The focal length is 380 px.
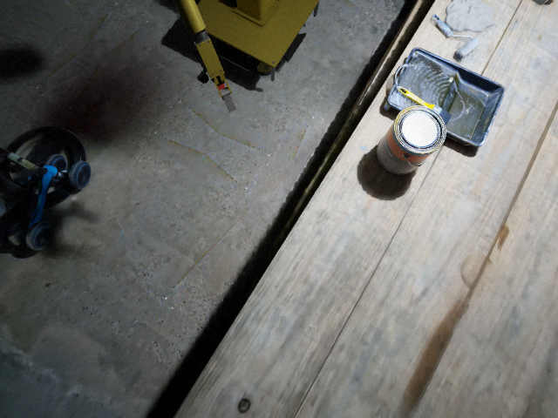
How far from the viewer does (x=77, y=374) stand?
163.3 cm

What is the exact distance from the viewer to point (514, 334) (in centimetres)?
111.7

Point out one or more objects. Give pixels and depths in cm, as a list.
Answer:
- small grey paint roller (469,46): 131.3 cm
- grey cloth rag (469,16): 135.7 cm
- paint roller tray (470,119): 128.1 cm

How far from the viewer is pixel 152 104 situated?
1.992 meters

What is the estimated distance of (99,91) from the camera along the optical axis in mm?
1995

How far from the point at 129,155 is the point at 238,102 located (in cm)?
63.2

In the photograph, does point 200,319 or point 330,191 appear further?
point 200,319

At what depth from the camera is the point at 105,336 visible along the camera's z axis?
1.682m

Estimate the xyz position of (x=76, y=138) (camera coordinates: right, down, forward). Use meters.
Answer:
(-1.012, -0.355, 1.874)

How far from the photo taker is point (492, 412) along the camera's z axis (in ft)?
3.491

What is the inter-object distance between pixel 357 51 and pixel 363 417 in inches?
73.61

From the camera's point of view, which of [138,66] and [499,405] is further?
[138,66]

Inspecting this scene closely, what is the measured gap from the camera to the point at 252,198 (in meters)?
1.889

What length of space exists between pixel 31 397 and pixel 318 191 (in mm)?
1521

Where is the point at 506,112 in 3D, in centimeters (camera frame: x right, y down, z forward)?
(78.8, -33.3, 129.8)

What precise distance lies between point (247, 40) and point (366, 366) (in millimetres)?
1516

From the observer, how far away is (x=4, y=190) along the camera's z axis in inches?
72.13

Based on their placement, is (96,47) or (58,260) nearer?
(58,260)
